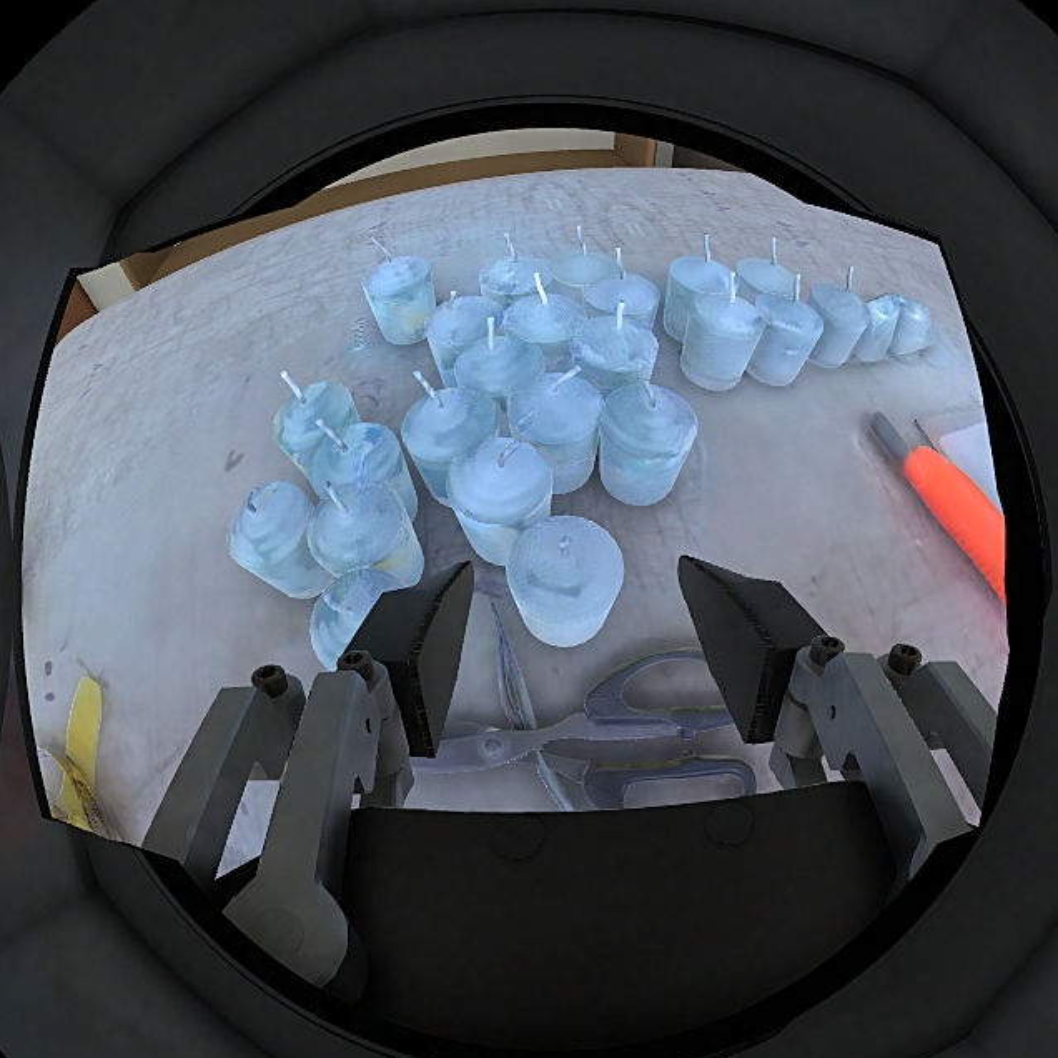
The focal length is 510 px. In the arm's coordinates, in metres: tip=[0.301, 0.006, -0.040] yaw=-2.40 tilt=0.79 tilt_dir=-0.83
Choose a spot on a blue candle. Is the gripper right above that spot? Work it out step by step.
Blue candle: pixel (563, 584)
Where the gripper would land: (574, 597)
Offset right in the image ~ -0.003 m
Offset up in the image ~ 0.004 m
Image right, in the arm's axes = (cos(yaw), sin(yaw)) = (cos(-2.40), sin(-2.40)) = (-0.737, -0.675)
Image up, in the arm's axes = (-sin(yaw), cos(yaw)) = (0.675, -0.737)
Move = offset right * image right + offset up * image up = -0.003 * (-0.737, -0.675) + 0.004 * (0.675, -0.737) = (0.005, -0.001) m
Target = tip + move = (0.301, 0.006) + (0.005, -0.001) = (0.306, 0.005) m
Length of the move = sqrt(0.005**2 + (-0.001)**2) = 0.005 m
Lined up (within 0.02 m)? 0.005 < 0.02, so yes
